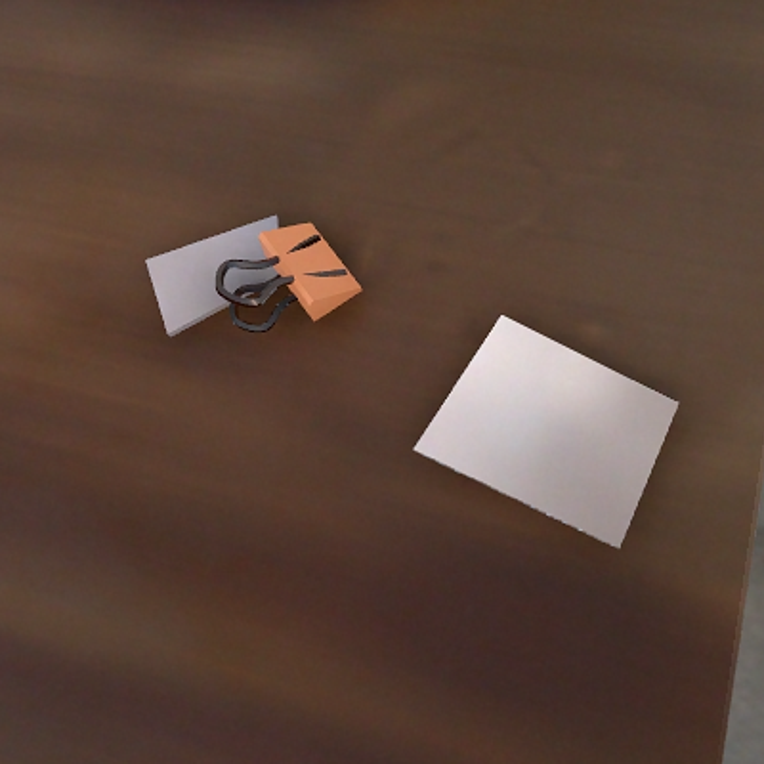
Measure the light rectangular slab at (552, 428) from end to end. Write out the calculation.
Real size: about 3.9 cm
Opposite edges: (456, 382), (649, 475)
Size in pixels = sqrt((649 - 456)^2 + (475 - 382)^2) = 214 px
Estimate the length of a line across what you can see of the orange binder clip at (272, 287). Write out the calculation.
Real size: about 2.5 cm
Opposite edges: (231, 315), (331, 248)
Size in pixels = sqrt((331 - 231)^2 + (315 - 248)^2) = 120 px
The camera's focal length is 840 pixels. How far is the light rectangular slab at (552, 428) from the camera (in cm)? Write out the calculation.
Depth = focal length * real size / size in pixels = 840 * 3.9 / 214 = 15.3 cm
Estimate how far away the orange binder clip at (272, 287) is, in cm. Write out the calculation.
Depth = focal length * real size / size in pixels = 840 * 2.5 / 120 = 17.5 cm
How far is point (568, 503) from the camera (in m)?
0.152
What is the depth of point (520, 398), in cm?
16.1
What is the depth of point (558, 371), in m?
0.161
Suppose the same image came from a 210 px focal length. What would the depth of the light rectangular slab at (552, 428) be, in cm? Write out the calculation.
Depth = focal length * real size / size in pixels = 210 * 3.9 / 214 = 3.8 cm
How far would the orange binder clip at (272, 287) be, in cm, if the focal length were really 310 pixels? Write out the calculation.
Depth = focal length * real size / size in pixels = 310 * 2.5 / 120 = 6.5 cm
